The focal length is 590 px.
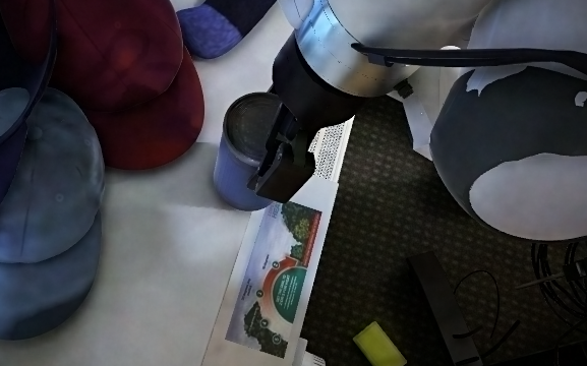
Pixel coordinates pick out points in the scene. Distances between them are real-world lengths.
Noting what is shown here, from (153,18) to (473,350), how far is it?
1073mm

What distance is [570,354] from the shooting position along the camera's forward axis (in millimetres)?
985

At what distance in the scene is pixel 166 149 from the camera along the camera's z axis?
60.6 cm

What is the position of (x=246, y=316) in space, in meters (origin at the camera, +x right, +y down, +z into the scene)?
(-0.059, 0.167, 0.740)

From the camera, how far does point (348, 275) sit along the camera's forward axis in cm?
144.2

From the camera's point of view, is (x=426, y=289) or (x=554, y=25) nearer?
(x=554, y=25)

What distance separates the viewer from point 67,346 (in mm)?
524

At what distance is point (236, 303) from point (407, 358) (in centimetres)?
76.9

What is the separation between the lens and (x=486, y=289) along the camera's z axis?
1501 millimetres

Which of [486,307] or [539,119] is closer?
[539,119]

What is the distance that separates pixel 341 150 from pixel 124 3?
15.54 inches

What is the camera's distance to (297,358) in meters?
0.74

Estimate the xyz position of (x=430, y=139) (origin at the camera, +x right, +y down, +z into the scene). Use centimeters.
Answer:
(6.9, -2.2, 30.1)

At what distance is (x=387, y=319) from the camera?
1417 mm

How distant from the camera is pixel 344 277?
143.8cm

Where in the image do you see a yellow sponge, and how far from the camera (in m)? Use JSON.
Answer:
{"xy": [376, 350], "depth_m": 1.358}

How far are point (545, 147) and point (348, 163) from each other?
1320mm
